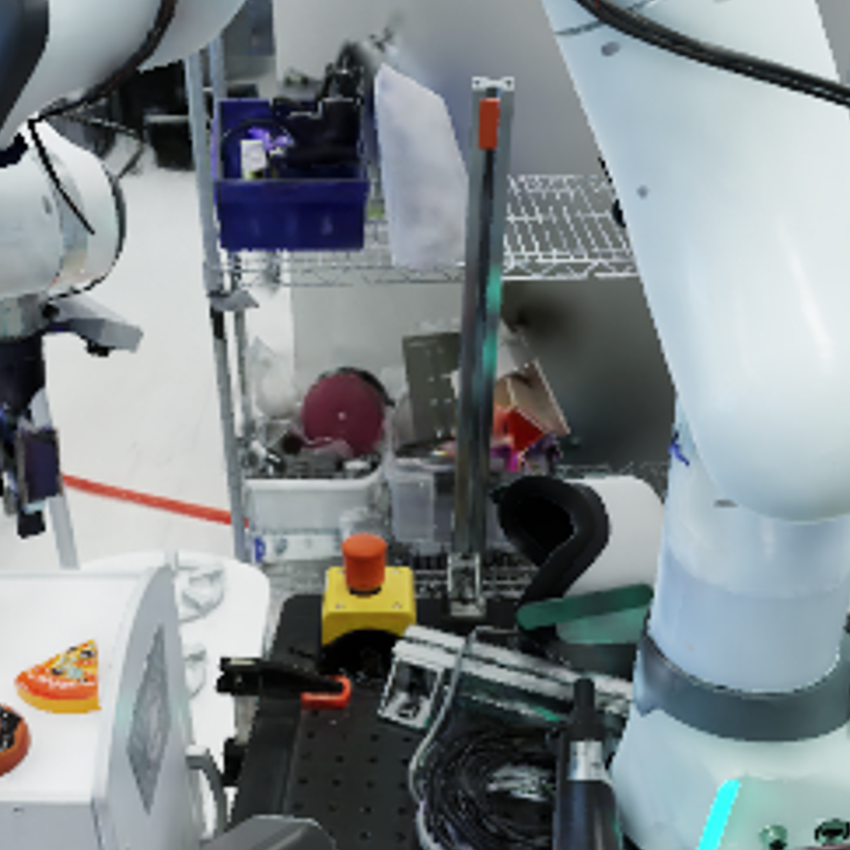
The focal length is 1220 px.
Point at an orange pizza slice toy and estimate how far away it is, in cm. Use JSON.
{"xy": [78, 687], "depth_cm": 84.0}
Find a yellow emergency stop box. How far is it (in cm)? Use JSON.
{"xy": [365, 610], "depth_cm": 100.5}
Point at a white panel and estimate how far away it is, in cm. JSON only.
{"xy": [141, 701], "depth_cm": 85.8}
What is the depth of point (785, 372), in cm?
53.0
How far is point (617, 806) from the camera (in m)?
0.80
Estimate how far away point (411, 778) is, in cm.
90.6
